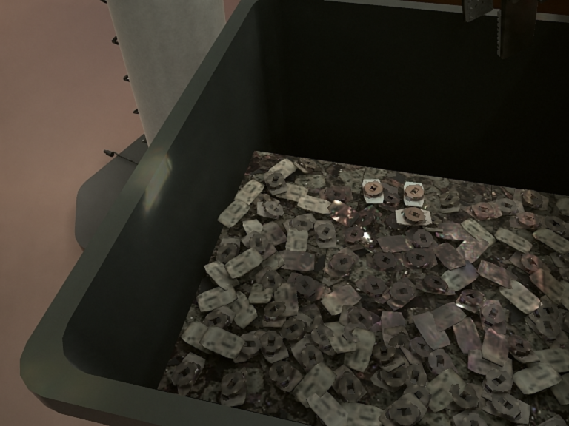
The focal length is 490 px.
What's the distance from my viewpoint to the small rectangular plate at 267,251? Report lengths in inches.
Answer: 16.2
Taking pixel 477,420 as the closer one, how much farther is pixel 32,176? Report lengths in inches.
Answer: 34.7
Find the depth of pixel 513,337. Report lengths in inches.
Answer: 14.3
Between pixel 28,201 and pixel 151,408, which is at greater depth?
Answer: pixel 28,201
What distance is pixel 284,393 from the camera at? Report lengths in inches.
Answer: 13.5
Say the depth of pixel 541,236. Report lengths in inches.
Answer: 16.8
